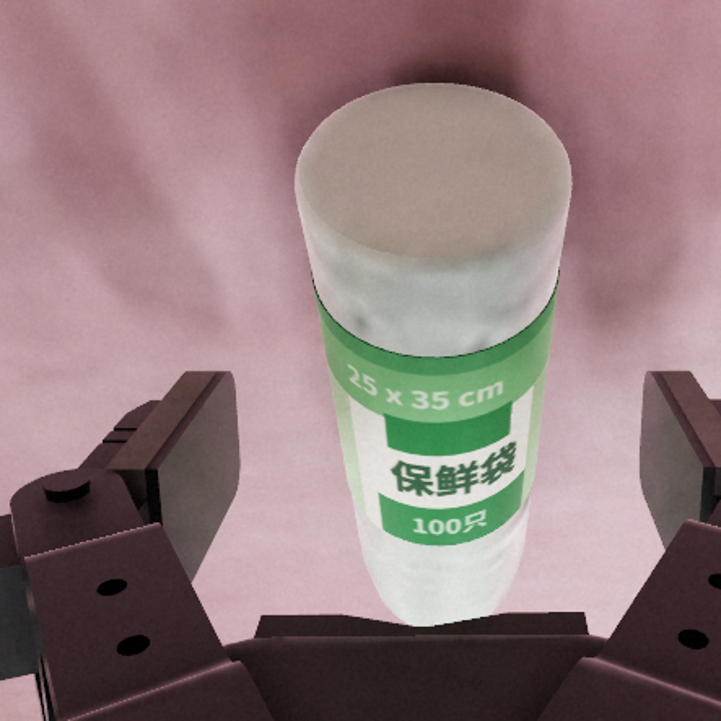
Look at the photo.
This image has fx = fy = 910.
Please estimate the fingertips' distance from pixel <476, 606>.
A) 5 centimeters
B) 8 centimeters
C) 15 centimeters
D) 26 centimeters
A)
